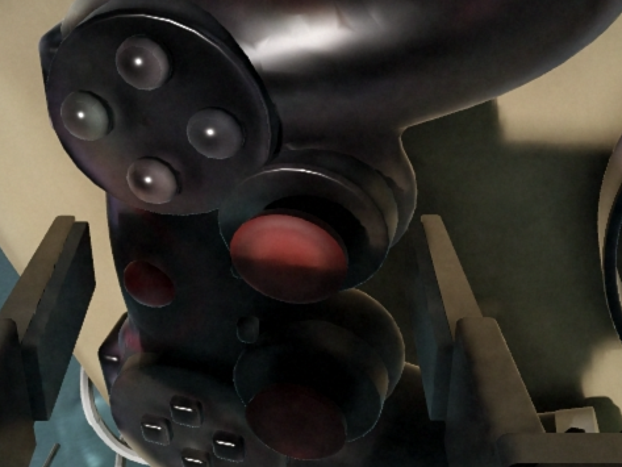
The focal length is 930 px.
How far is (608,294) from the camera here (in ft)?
0.716

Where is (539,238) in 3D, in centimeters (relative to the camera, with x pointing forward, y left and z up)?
(23.7, -5.8, -0.1)

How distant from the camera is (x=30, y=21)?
0.731 ft

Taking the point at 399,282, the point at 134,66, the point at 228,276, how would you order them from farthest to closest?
the point at 399,282, the point at 228,276, the point at 134,66

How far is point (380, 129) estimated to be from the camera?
172 mm

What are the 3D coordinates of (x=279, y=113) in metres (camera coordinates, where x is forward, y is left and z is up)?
(0.167, 0.006, 0.022)

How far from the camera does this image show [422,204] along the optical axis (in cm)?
23.6

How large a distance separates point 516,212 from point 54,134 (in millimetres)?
120

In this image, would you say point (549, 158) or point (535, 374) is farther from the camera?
point (535, 374)

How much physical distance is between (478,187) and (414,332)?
5.0 centimetres

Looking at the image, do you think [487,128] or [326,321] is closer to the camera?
[326,321]

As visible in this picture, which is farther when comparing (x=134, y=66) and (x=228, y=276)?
(x=228, y=276)

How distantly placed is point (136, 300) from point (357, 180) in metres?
0.065

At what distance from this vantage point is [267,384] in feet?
0.664

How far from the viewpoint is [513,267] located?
0.243 metres

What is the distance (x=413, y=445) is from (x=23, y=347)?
0.097m

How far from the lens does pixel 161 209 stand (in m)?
0.182

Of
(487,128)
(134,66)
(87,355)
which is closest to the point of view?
(134,66)

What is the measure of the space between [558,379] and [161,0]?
16.1 centimetres

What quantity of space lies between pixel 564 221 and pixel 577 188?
0.010 m

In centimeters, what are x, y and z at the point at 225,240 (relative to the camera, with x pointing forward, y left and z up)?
(18.2, 1.7, -0.1)

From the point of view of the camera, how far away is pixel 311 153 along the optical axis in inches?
6.74

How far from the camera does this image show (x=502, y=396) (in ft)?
0.477
